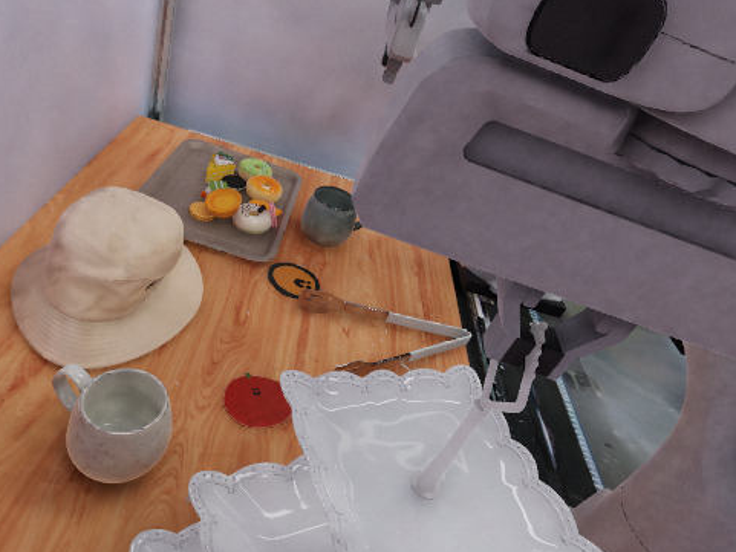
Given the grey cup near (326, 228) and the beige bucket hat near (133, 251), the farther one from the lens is the grey cup.
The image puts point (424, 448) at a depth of 13.0 in.
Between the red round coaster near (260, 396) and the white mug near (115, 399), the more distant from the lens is the red round coaster.
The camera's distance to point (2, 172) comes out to 25.8 in.
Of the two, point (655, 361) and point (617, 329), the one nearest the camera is point (617, 329).
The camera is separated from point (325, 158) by 50.6 in.
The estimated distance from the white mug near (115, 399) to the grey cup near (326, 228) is 18.6 in.
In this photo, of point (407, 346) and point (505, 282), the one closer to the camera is point (505, 282).
